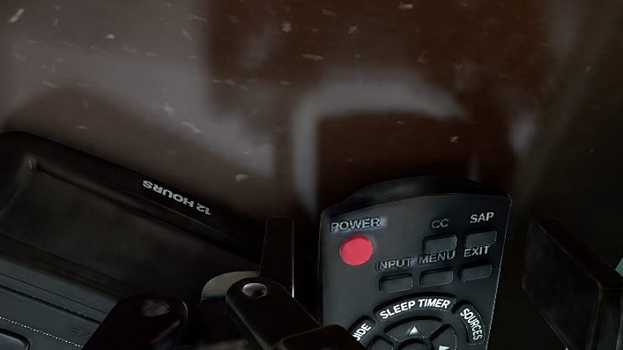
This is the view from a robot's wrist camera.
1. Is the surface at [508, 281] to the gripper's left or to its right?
right
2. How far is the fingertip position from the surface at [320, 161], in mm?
around 32 millimeters
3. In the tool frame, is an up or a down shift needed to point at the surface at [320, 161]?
up
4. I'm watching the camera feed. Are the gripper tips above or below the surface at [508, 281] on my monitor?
above
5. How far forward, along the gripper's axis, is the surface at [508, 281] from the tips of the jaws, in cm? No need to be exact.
around 2 centimeters
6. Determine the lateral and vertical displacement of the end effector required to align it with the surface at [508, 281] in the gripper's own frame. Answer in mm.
38 millimeters right; 23 millimeters down
